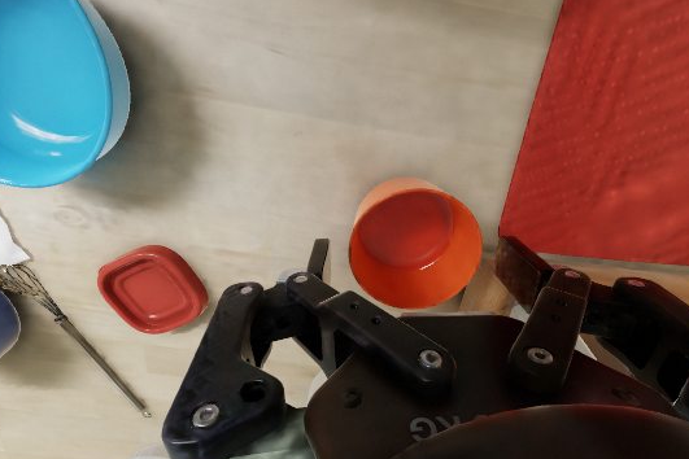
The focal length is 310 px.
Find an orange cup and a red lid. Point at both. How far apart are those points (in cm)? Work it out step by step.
Orange cup: at (419, 257), depth: about 21.4 cm
Red lid: at (165, 282), depth: about 23.0 cm
Difference across the image: about 18.7 cm
Depth difference = 23.0 - 21.4 = 1.6 cm
Total distance = sqrt(difference across the image^2 + depth difference^2) = sqrt(18.7^2 + 1.6^2) = 18.8 cm
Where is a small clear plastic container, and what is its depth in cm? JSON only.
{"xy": [158, 455], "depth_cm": 30.0}
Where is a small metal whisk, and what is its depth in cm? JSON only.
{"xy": [86, 345], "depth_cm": 25.7}
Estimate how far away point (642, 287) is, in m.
0.10
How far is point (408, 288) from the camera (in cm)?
20.0
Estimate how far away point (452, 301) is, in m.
0.24
